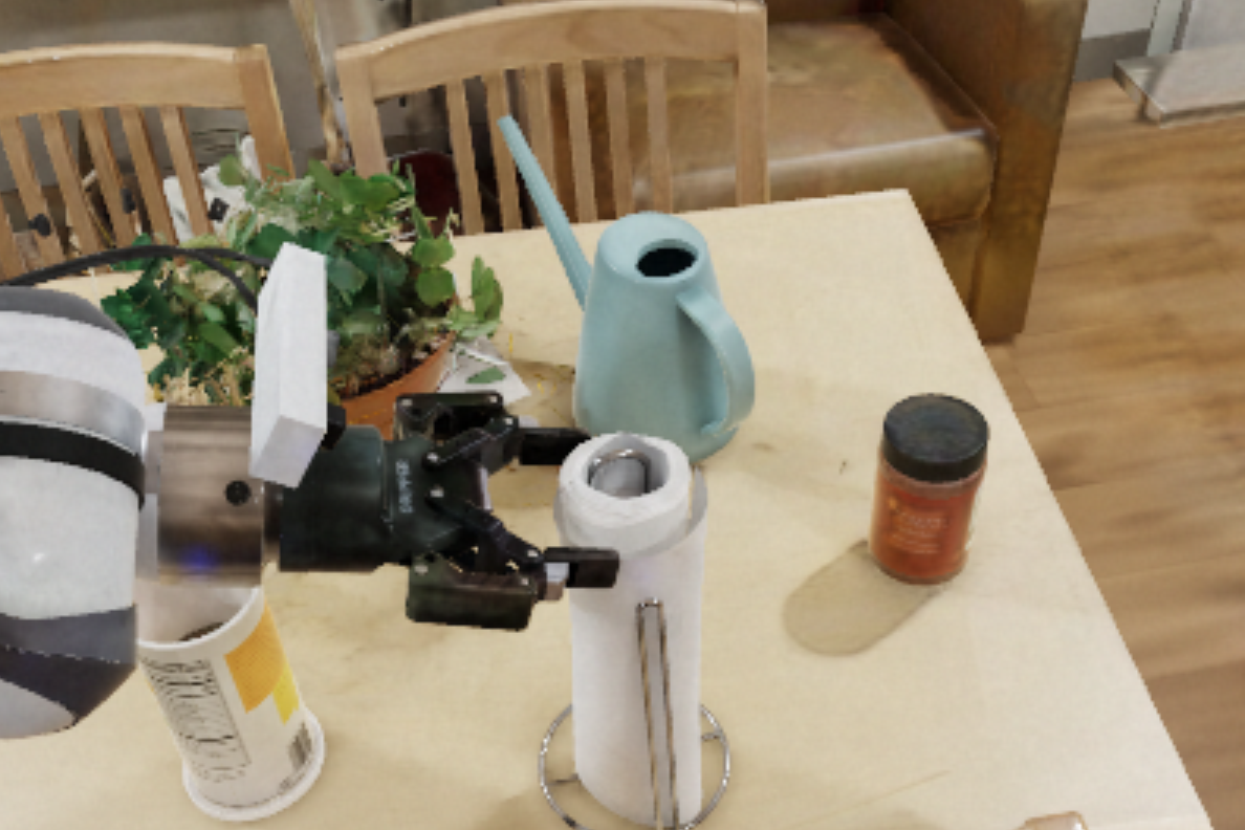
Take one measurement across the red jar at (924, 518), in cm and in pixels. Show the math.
Actual size ≈ 7.2 cm
Edges: (871, 511), (973, 526)
Size in the image = sqrt((973 - 871)^2 + (526 - 511)^2) = 103 px
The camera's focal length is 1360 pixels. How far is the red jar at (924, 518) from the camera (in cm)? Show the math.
Depth = focal length * actual size / size in the image = 1360 * 7.2 / 103 = 95.1 cm
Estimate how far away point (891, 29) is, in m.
2.322
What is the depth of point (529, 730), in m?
0.931
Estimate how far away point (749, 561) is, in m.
1.030
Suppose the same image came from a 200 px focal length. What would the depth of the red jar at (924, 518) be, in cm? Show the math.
Depth = focal length * actual size / size in the image = 200 * 7.2 / 103 = 14.0 cm
